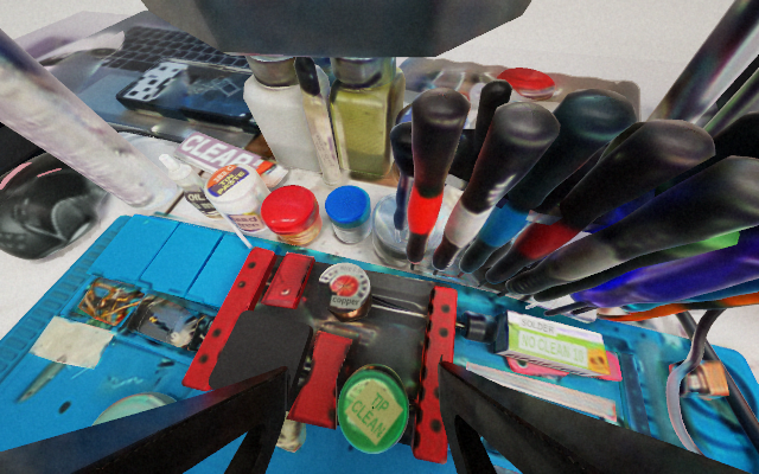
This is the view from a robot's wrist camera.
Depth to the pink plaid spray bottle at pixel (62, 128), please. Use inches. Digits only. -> 5.3
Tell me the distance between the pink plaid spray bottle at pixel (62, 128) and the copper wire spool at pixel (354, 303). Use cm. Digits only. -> 20.1
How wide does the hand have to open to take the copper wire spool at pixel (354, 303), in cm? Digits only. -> 2.8
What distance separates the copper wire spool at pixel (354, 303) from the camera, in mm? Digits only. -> 112
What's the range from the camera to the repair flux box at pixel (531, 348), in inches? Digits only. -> 4.7
